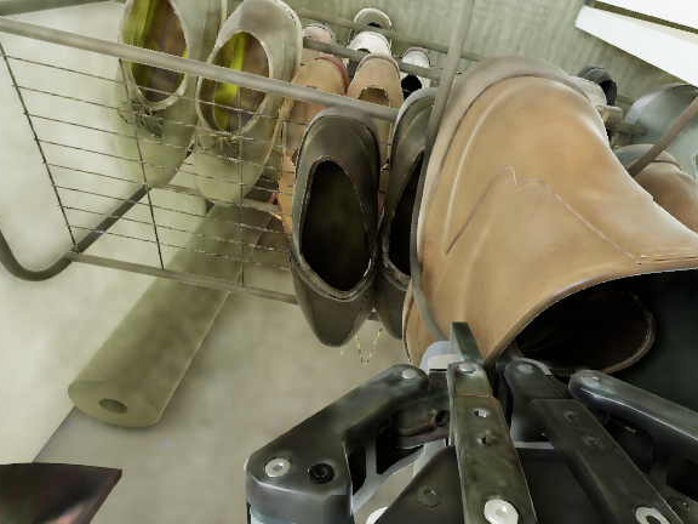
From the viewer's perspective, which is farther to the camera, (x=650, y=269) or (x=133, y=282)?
(x=133, y=282)

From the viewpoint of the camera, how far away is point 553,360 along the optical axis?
177mm

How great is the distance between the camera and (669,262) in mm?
89

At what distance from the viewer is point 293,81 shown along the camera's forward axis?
494 mm

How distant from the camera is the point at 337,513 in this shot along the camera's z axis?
76 mm

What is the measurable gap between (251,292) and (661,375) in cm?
47.4

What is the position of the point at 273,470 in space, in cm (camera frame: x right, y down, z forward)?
(-1.5, 4.4, 8.3)

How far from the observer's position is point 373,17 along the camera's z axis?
2.353 feet

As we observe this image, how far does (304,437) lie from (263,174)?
100.3cm

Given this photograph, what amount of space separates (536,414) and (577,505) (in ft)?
0.081

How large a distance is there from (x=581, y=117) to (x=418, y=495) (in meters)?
0.159

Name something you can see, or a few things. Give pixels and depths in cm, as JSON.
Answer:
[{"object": "brown shoe", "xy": [516, 182], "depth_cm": 14.6}, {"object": "rolled mat", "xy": [129, 397], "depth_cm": 57.4}, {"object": "dark loafer", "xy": [344, 245], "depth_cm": 43.0}]

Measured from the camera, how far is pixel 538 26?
724 mm

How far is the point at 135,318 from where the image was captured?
0.645 meters

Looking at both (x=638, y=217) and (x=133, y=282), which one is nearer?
(x=638, y=217)

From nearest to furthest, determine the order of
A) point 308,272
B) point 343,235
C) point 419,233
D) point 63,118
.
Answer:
point 419,233 < point 308,272 < point 343,235 < point 63,118

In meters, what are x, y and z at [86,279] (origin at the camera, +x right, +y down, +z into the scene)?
(-0.387, 0.027, 0.622)

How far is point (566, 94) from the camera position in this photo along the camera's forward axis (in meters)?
0.165
